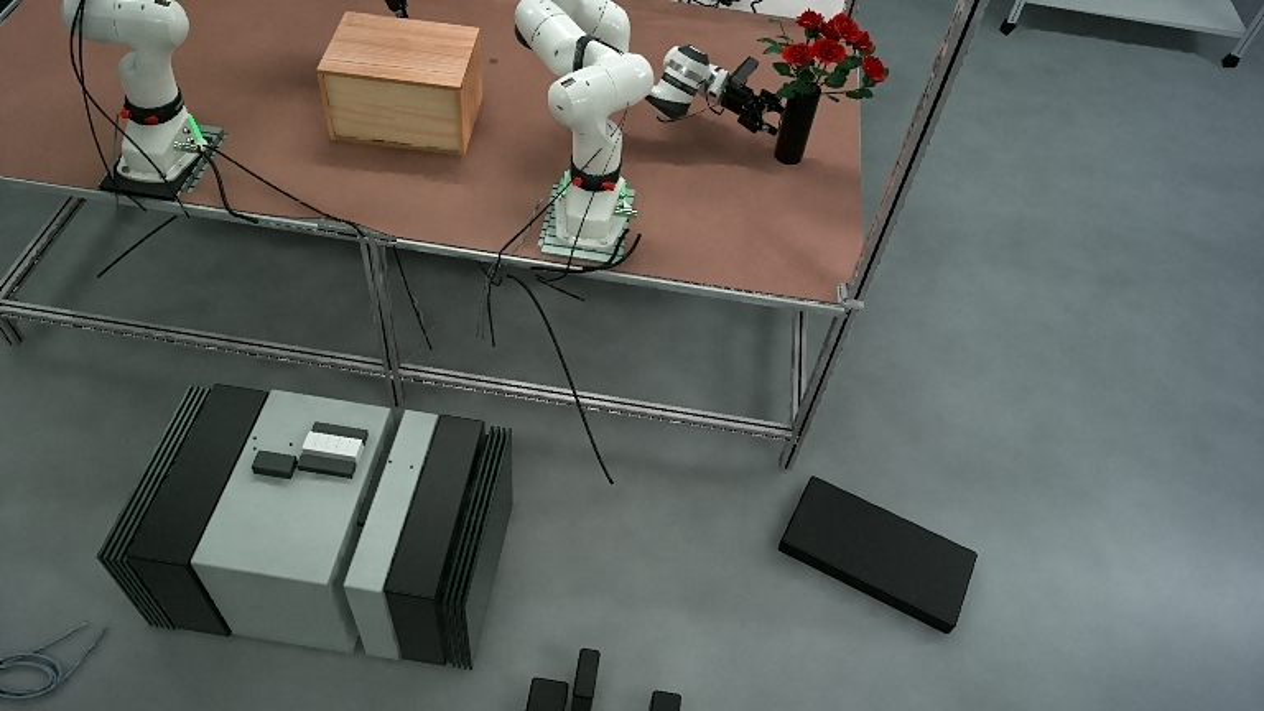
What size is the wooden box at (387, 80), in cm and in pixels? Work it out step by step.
True size ≈ 42.0 cm
Endpoints: (317, 72), (481, 92)
Size in the image = √((481 - 317)² + (92 - 72)²) = 165 px
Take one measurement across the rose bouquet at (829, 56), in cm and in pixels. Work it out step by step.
True size ≈ 23.2 cm
Endpoints: (778, 73), (872, 42)
Size in the image = √((872 - 778)² + (73 - 42)²) = 99 px
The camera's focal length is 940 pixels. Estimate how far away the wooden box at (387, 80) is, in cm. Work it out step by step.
Depth = focal length × true size / size in the image = 940 × 42.0 / 165 = 239.3 cm
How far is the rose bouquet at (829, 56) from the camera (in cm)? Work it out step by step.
Depth = focal length × true size / size in the image = 940 × 23.2 / 99 = 220.3 cm
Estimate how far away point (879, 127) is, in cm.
389.2
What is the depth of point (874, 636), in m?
2.489
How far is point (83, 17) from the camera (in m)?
1.999
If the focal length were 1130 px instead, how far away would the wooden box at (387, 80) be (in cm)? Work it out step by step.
Depth = focal length × true size / size in the image = 1130 × 42.0 / 165 = 287.6 cm
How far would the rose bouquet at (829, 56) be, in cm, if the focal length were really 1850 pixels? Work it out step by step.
Depth = focal length × true size / size in the image = 1850 × 23.2 / 99 = 433.5 cm
